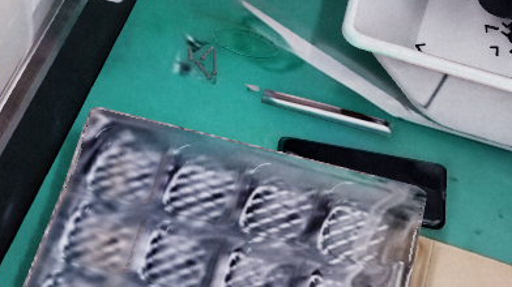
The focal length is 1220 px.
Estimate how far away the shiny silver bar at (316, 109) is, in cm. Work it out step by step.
True span ≈ 13.6 cm
Edges: (262, 95), (391, 130)
Apparent span = sqrt((391 - 262)^2 + (130 - 95)^2) = 134 px
Distance = focal length * true span / apparent span = 1220 * 13.6 / 134 = 123.8 cm
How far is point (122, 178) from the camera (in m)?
1.128
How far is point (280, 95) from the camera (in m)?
1.269
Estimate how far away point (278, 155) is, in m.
1.126
